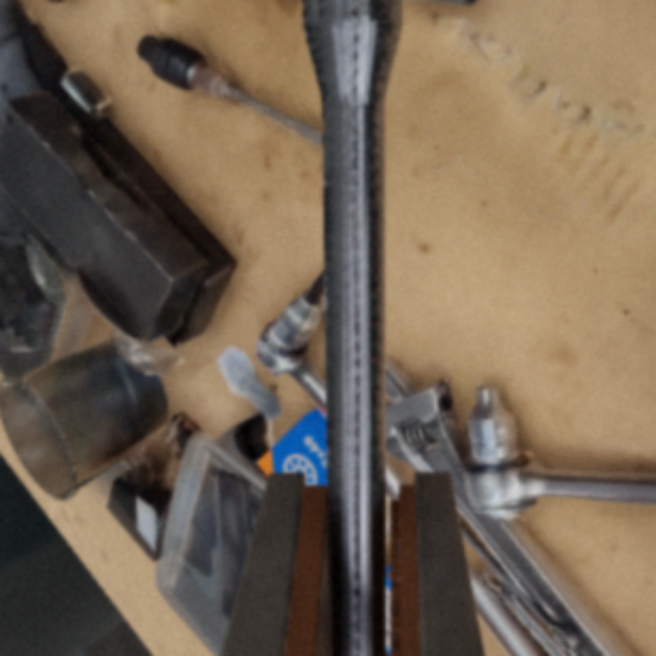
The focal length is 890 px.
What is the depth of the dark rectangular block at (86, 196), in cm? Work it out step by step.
Actual size ≈ 15.3 cm
Opposite edges: (4, 105), (206, 330)
Size in the image = √((206 - 4)² + (330 - 105)²) = 302 px
Depth = focal length · actual size / size in the image = 890 · 15.3 / 302 = 45.1 cm
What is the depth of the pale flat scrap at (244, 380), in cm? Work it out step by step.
Actual size ≈ 4.7 cm
Opposite edges: (223, 352), (274, 419)
Size in the image = √((274 - 223)² + (419 - 352)²) = 84 px
Depth = focal length · actual size / size in the image = 890 · 4.7 / 84 = 49.8 cm
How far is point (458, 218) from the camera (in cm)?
34.9
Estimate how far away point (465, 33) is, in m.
0.32
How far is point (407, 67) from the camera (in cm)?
33.9
